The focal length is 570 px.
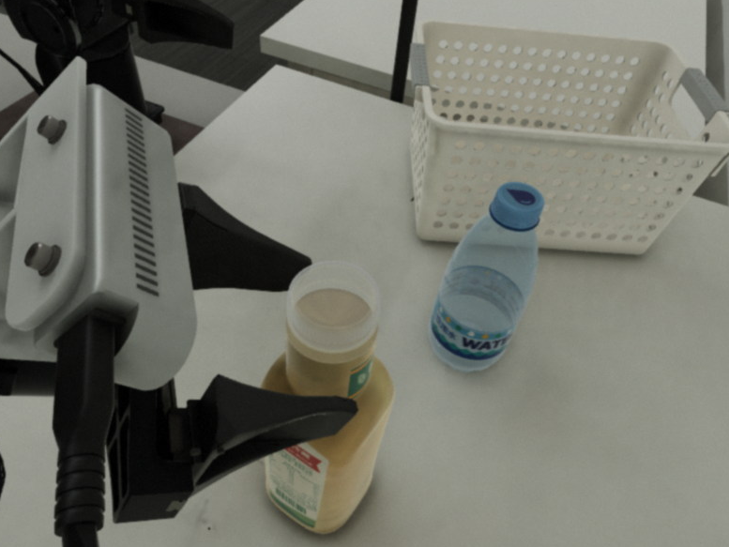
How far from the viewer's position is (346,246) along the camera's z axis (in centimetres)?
54.0

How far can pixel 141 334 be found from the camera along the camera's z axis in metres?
0.113

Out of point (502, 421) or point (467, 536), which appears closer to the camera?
point (467, 536)

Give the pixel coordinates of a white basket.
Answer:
(554, 167)

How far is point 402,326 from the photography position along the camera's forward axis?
18.99 inches

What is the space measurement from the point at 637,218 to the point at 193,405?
1.520 feet

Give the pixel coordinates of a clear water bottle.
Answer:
[495,303]

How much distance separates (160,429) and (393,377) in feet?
0.912

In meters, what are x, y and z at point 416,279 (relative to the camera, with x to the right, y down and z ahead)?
(0.047, 0.005, 0.520)

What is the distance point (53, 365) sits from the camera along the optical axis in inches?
7.00

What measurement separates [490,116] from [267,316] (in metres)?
0.339

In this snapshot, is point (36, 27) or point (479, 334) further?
point (36, 27)

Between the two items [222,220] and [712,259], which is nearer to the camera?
[222,220]

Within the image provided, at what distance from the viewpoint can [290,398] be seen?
0.206m

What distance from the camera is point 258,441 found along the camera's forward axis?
0.218 m

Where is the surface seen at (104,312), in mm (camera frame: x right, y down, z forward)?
(-50, 8, 110)

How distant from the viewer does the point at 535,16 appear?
91.6 cm

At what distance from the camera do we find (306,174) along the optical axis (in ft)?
1.983

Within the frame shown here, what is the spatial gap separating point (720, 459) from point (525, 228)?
0.811ft
